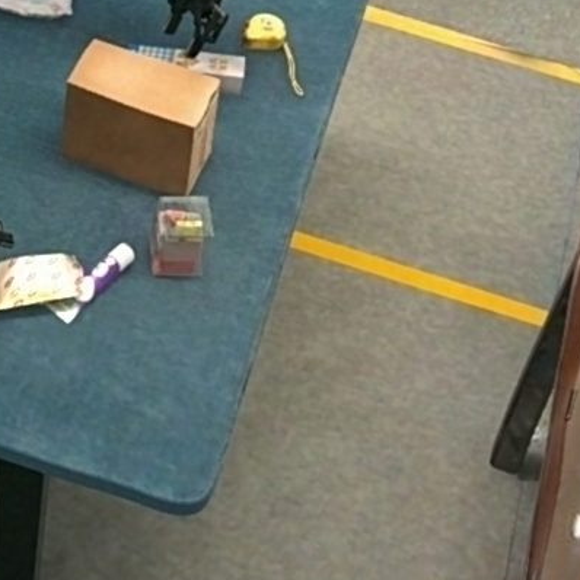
(1) Give the depth of the cardboard box at x=124, y=133 relative to the camera.
[1] 2.99 m
[2] 1.44 m
Solution: [1]
(2) How far is the clear plastic box at x=177, y=247 from where the picture was taken?
[1] 2.89 m
[2] 1.34 m
[3] 0.29 m
[4] 0.63 m
Solution: [1]
(3) Estimate depth: the yellow tape measure at x=261, y=31.
[1] 6.13 m
[2] 3.30 m
[3] 11.39 m
Solution: [2]
(4) Give me the depth of the point at x=8, y=510.
[1] 0.69 m
[2] 1.45 m
[3] 3.05 m
[4] 6.43 m
Solution: [3]
(5) Of the point at x=166, y=153 and the point at x=402, y=213, which is a longer way from the camera?
[1] the point at x=402, y=213
[2] the point at x=166, y=153
Solution: [1]
